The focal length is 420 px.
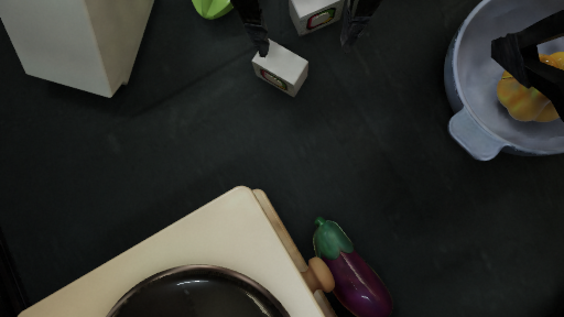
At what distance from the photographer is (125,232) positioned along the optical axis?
1.129ft

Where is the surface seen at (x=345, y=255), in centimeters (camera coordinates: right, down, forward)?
(4.6, 7.1, 30.8)

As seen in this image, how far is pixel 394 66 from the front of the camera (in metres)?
0.350

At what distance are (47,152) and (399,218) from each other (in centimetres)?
29.4

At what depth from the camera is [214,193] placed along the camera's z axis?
345 mm

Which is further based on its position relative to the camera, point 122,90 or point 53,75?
point 122,90

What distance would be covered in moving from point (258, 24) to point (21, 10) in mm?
163

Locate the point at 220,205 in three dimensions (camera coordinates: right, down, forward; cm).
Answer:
(-3.4, 2.6, 23.4)

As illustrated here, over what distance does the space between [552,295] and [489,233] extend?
6.4cm

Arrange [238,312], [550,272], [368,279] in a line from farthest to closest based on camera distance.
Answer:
1. [550,272]
2. [368,279]
3. [238,312]

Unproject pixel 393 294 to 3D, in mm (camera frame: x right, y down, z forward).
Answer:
(87, 106, 331)

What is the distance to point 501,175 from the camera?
13.27 inches

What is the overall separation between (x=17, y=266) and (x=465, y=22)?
392mm

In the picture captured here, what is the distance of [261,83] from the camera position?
1.158 ft

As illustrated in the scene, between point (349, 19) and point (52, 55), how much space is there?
0.217m

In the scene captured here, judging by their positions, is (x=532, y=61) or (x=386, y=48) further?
(x=386, y=48)

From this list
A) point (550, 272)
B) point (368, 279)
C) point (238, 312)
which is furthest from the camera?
point (550, 272)

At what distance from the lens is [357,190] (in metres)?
0.340

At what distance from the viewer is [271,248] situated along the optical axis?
230mm

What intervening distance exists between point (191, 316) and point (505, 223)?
0.828 feet

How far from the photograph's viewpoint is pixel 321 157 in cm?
34.4

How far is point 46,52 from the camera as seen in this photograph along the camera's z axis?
0.311m
